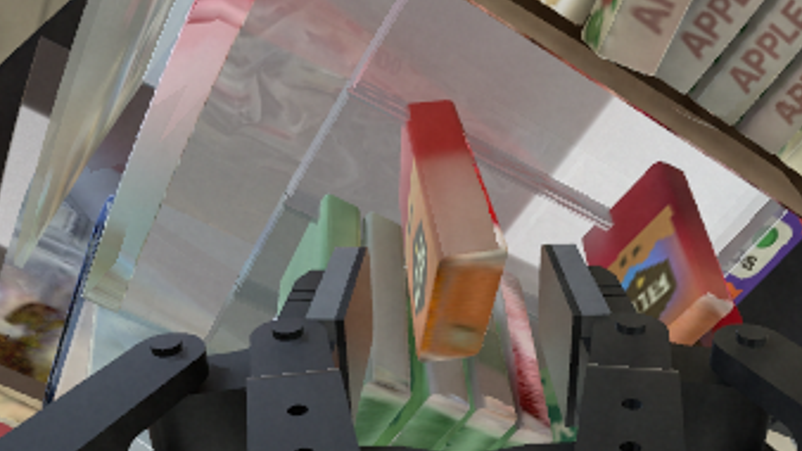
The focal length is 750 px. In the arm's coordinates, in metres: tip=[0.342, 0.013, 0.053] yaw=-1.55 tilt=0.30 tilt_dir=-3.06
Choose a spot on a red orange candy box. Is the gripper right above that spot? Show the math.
Red orange candy box: pixel (433, 221)
Where the gripper would land: (454, 268)
Gap right in the image ≈ -0.005 m
Gap up in the image ≈ 0.003 m
Image right, in the arm's axes = (cos(yaw), sin(yaw)) = (cos(-1.55), sin(-1.55)) = (0.021, -1.000)
Image up, in the arm's axes = (-sin(yaw), cos(yaw)) = (1.000, 0.021)
Move = gap right × image right + gap up × image up = -0.005 × (0.021, -1.000) + 0.003 × (1.000, 0.021) = (0.003, 0.005) m
Target = tip + move = (0.342, 0.013) + (0.003, 0.005) = (0.345, 0.018) m
Length of the move = √(0.003² + 0.005²) = 0.006 m
Lined up (within 0.02 m)? 0.006 < 0.02, so yes
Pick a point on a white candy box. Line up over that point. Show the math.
White candy box: pixel (774, 17)
Where the gripper would land: (454, 268)
Gap right in the image ≈ 0.087 m
Gap up in the image ≈ 0.038 m
Image right, in the arm's axes = (cos(yaw), sin(yaw)) = (cos(-1.55), sin(-1.55)) = (0.021, -1.000)
Image up, in the arm's axes = (-sin(yaw), cos(yaw)) = (1.000, 0.021)
Move = gap right × image right + gap up × image up = 0.087 × (0.021, -1.000) + 0.038 × (1.000, 0.021) = (0.040, -0.086) m
Target = tip + move = (0.342, 0.013) + (0.040, -0.086) = (0.382, -0.073) m
Length of the move = √(0.040² + (-0.086)²) = 0.095 m
Already lined up (within 0.02 m)? 0.095 ≥ 0.02, so no
